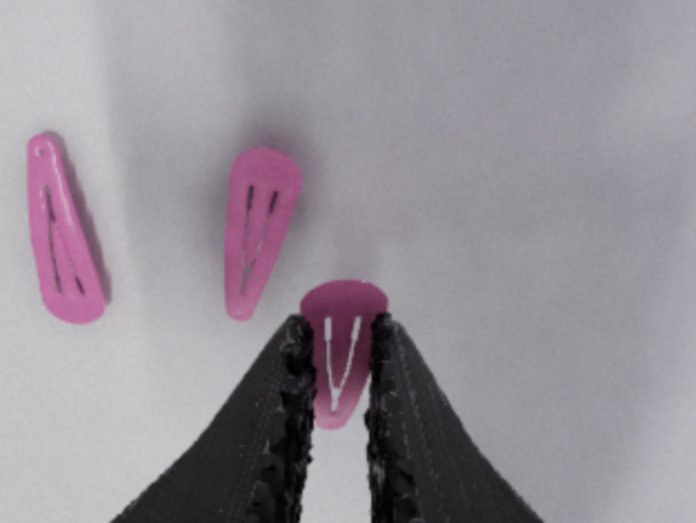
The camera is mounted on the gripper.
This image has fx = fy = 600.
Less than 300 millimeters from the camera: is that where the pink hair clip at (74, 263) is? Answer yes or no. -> yes
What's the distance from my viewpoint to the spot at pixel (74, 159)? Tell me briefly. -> Roughly 111 millimeters from the viewpoint.
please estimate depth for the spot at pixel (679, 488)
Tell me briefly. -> I'd say 171 millimeters.
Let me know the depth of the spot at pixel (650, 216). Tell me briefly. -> Looks like 115 millimeters.
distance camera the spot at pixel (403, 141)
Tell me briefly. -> It's about 106 millimeters away.
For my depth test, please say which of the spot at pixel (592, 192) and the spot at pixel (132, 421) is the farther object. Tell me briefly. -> That would be the spot at pixel (132, 421).
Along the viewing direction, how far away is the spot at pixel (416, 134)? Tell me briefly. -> Its depth is about 105 millimeters.
